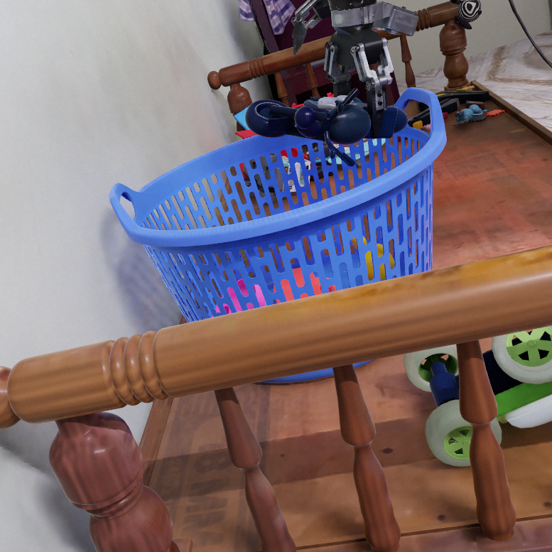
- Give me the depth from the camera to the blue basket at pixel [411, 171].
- About 82.4cm from the camera.
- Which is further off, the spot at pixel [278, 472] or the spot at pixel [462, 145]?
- Looks like the spot at pixel [462, 145].
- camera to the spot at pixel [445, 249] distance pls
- 121.6cm.
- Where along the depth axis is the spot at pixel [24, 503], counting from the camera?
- Roughly 63.6cm from the viewpoint.
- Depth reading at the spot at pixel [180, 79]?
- 186.6cm.
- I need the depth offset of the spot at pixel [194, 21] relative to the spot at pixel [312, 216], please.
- About 156.1cm further away.
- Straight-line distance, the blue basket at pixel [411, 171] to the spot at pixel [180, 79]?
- Roughly 120.1cm in a straight line.
